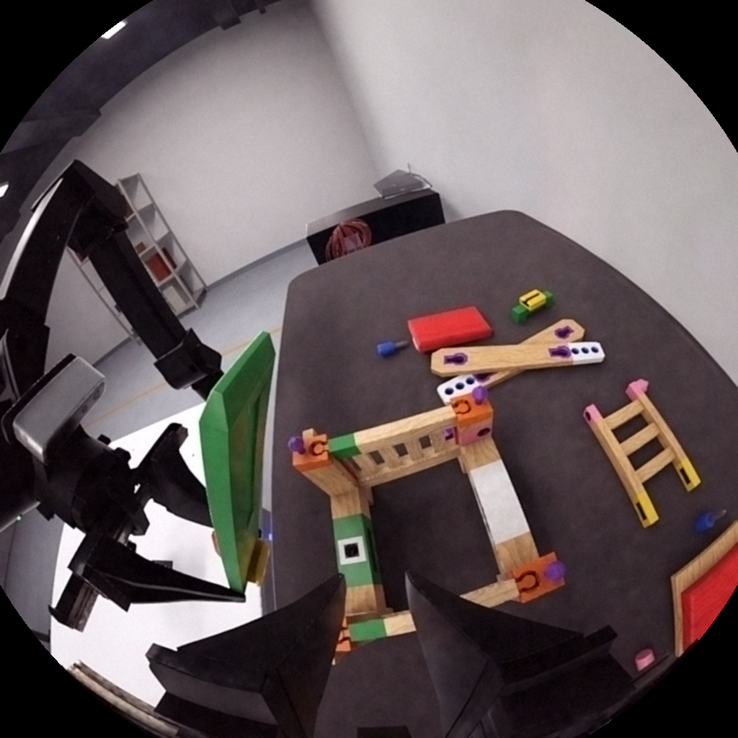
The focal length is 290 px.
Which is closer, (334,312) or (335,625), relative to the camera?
(335,625)

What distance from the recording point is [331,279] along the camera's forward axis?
71.2cm

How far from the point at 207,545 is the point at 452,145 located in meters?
1.398

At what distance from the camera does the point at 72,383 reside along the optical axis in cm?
9.5

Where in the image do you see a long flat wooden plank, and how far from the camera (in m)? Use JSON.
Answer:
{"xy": [528, 354], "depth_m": 0.358}

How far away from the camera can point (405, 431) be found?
0.227 metres

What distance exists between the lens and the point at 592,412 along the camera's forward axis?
0.274m

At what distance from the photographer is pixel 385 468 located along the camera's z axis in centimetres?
27.5

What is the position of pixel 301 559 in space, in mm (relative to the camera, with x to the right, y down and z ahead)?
(-77, 219, 284)

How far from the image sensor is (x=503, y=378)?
14.25 inches

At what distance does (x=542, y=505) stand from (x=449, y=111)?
1220 mm

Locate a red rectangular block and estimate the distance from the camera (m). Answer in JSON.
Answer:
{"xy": [466, 329], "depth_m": 0.419}

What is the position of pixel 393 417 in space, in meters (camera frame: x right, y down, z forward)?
(0.032, 0.064, 0.384)

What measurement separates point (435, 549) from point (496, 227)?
74.7cm

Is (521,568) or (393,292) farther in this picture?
(393,292)

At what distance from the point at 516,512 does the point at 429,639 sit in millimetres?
171

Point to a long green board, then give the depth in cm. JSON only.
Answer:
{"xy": [236, 456], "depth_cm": 6.9}

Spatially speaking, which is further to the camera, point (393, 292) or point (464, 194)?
point (464, 194)

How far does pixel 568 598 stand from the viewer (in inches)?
6.75

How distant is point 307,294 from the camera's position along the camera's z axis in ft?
2.292
